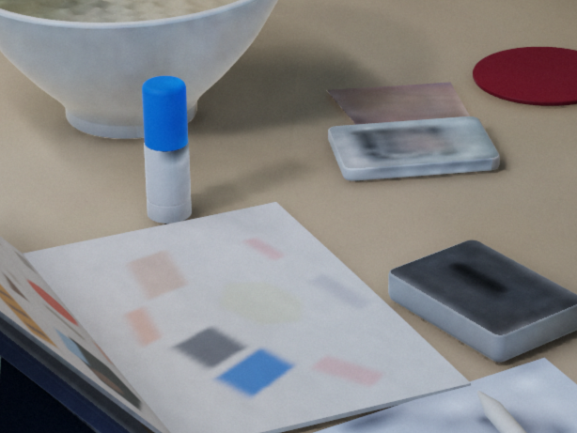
Prompt: For this image, determine the depth of the small gray box @ column 481, row 314. A rough figure will do.
Response: approximately 99 centimetres

Prompt: The flat whitish box @ column 451, row 146 vs the open booklet @ column 185, row 368: is the first one nearer the camera?
Response: nope

Prompt: Given 60 centimetres, is the red round coaster @ column 554, row 83 nearer the camera than that?
Response: nope

Prompt: Is the distance from the camera to pixel column 207, row 38 greater than the distance to pixel column 371, row 380?
Response: yep

Prompt: How far from the camera would you say pixel column 414, row 303 is? A rough figure will do.
Response: approximately 102 centimetres

Prompt: How much distance separates the camera from pixel column 548, row 426? A rough figure will do.
Response: approximately 93 centimetres

Prompt: Could you estimate how far pixel column 77, row 254 is from the camera? A rough figure will do.
Response: approximately 108 centimetres

Prompt: How far into the scene is pixel column 168, row 250, counting from the camera? A rough figure will do.
Response: approximately 109 centimetres

